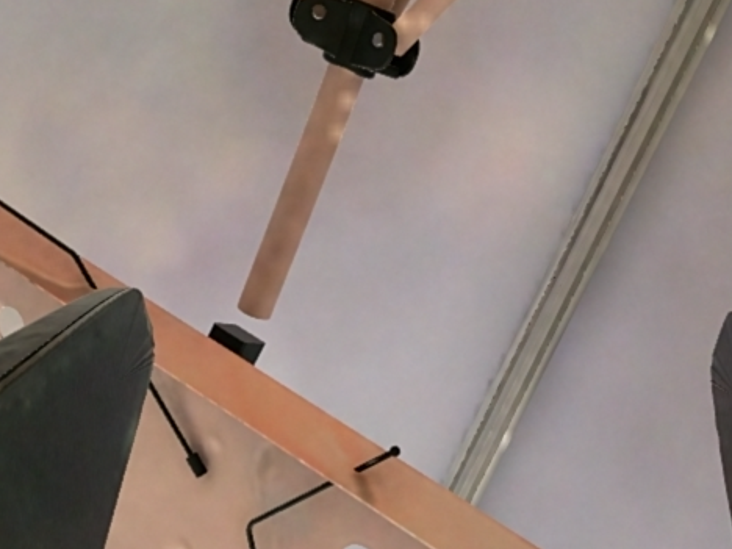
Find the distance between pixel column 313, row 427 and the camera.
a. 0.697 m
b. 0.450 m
b
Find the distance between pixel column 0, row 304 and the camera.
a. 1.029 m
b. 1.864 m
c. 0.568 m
c
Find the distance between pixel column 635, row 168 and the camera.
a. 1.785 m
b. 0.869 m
b
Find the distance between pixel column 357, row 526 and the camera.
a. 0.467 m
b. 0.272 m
a
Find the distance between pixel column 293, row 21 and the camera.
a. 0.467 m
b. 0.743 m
a
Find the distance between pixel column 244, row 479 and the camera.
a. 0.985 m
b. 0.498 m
b
